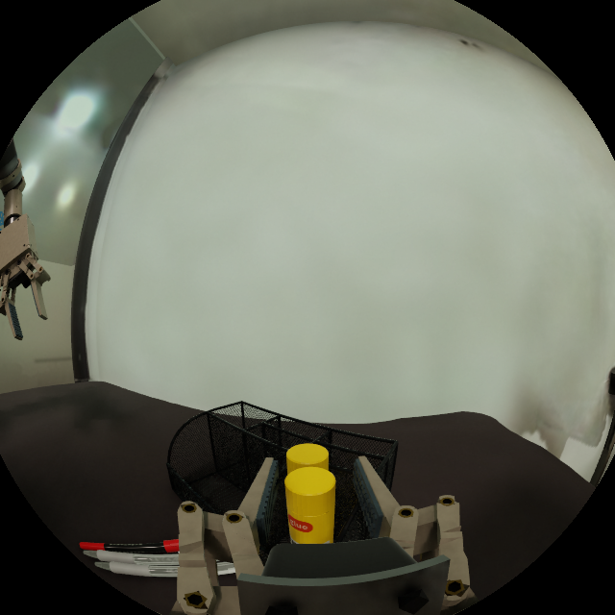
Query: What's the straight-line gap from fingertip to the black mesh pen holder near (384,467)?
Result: 7.6cm
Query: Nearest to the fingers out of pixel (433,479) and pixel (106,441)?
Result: pixel (433,479)
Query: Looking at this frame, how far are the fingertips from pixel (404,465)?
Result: 24.0cm
